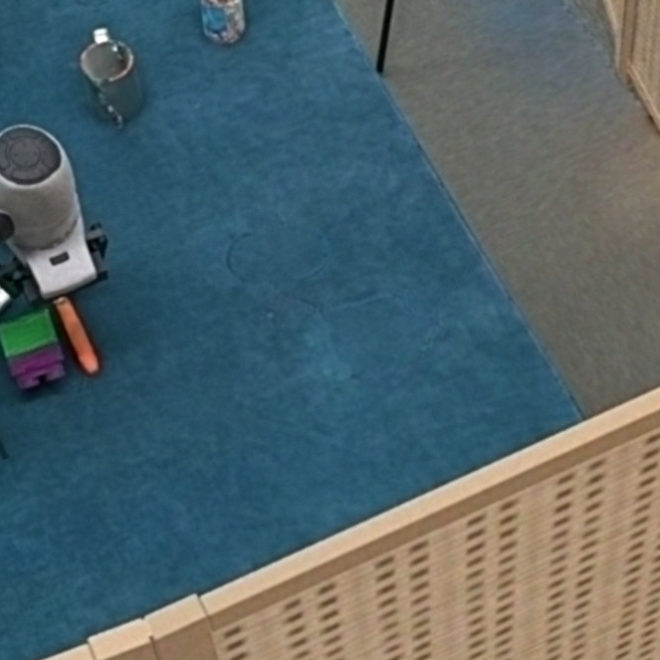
nearest pick (the spot at pixel (529, 591), the purple toy block at (39, 361)) = spot at pixel (529, 591)
camera depth of the metal cup at (120, 91) (metres) = 2.6
distance from camera to the spot at pixel (462, 279) (metres) = 2.5
the spot at pixel (138, 46) range from camera (metres) = 2.7
camera range to the spot at pixel (228, 77) (metres) = 2.7
true distance the metal cup at (120, 91) to the spot at pixel (75, 655) (metres) = 1.5
the spot at pixel (75, 655)-to-spot at pixel (515, 408) depth gap (metres) = 1.2
